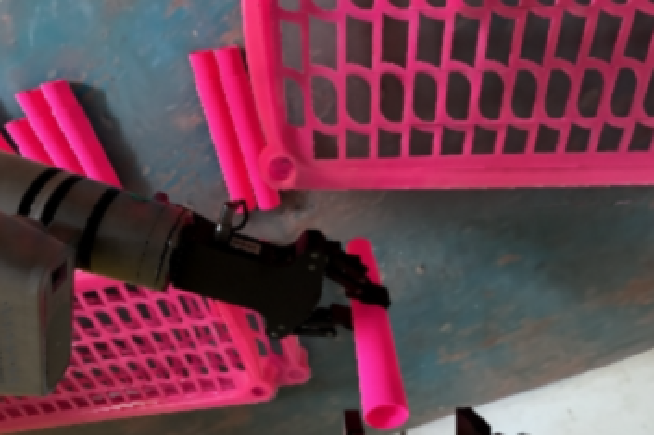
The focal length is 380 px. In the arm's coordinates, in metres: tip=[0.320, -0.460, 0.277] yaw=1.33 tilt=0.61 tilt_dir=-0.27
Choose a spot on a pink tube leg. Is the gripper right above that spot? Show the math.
Pink tube leg: at (371, 330)
Going straight down, the gripper lands at: (357, 166)
Error right in the image ≈ -0.007 m (as if seen from straight overhead; perspective puts the point's pixel right of the landing spot)
Error up in the image ≈ -0.019 m
Image right, in the arm's axes = (cos(yaw), sin(yaw)) = (cos(1.33), sin(1.33)) = (0.238, 0.971)
Image up, in the arm's axes = (-sin(yaw), cos(yaw)) = (-0.971, 0.238)
Move = error right × image right + error up × image up = -0.007 × (0.238, 0.971) + (-0.019) × (-0.971, 0.238) = (0.017, -0.011) m
Target = tip + move = (0.320, -0.460) + (0.017, -0.011) = (0.337, -0.471) m
Length of the move = √(0.017² + (-0.011)²) = 0.02025 m
Lined up (within 0.02 m)? 0.02025 ≥ 0.02, so no
